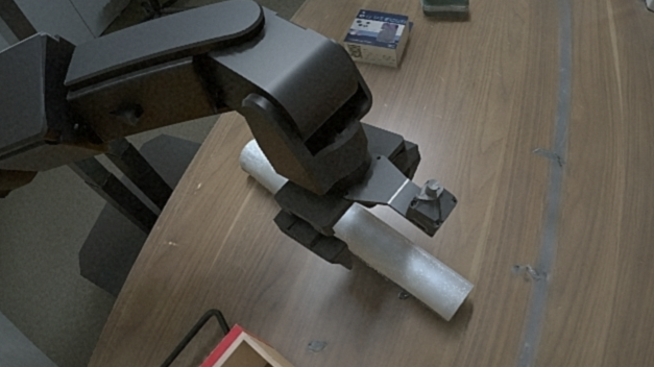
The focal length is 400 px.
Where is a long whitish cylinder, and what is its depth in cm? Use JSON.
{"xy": [428, 276], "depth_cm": 38.1}
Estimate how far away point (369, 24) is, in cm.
54.6
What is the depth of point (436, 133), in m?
0.501
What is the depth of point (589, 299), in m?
0.395
